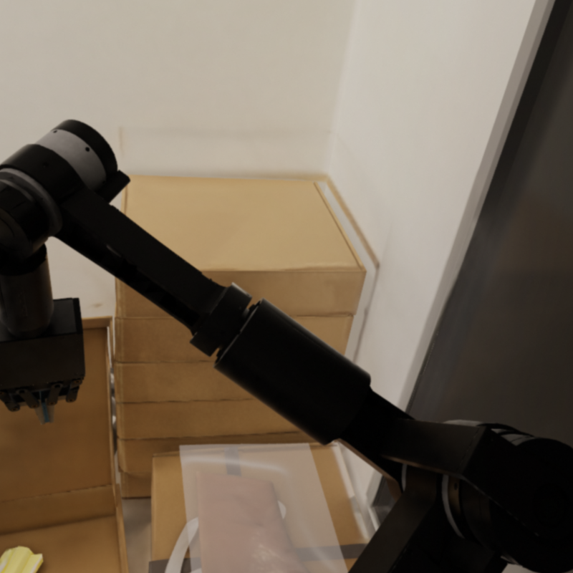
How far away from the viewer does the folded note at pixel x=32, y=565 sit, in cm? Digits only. 94.5
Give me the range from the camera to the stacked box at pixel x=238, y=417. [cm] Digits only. 102.2
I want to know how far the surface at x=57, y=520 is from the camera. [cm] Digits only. 103.4
